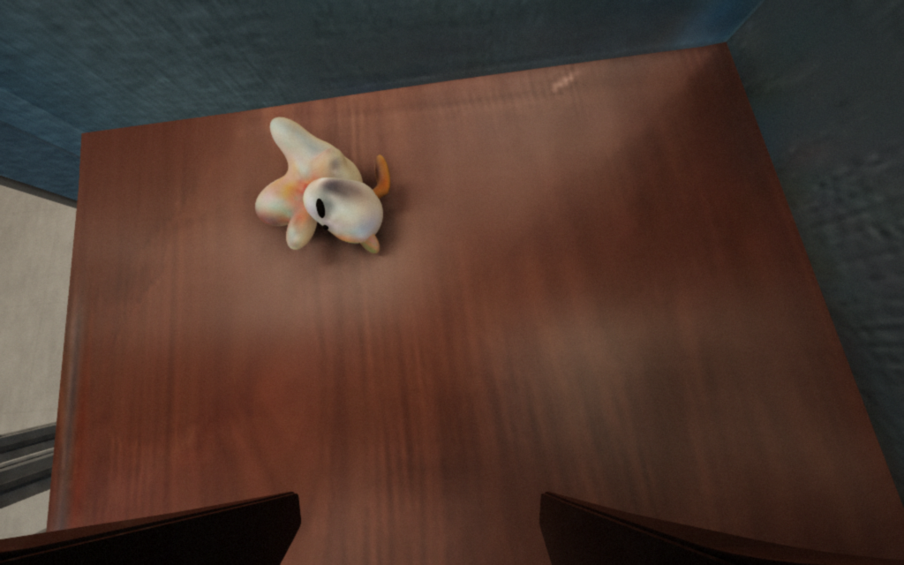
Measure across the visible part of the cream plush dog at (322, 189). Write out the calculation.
Actual size ≈ 5.1 cm
Edges: (275, 180), (380, 200)
Size in the image = √((380 - 275)² + (200 - 180)²) = 107 px
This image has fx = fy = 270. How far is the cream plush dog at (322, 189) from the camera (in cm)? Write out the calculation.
Depth = focal length · actual size / size in the image = 270 · 5.1 / 107 = 12.9 cm
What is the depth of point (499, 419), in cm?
13.0
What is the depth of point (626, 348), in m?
0.134
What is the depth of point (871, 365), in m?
0.124
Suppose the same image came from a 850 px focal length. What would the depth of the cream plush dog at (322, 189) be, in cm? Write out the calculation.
Depth = focal length · actual size / size in the image = 850 · 5.1 / 107 = 40.5 cm
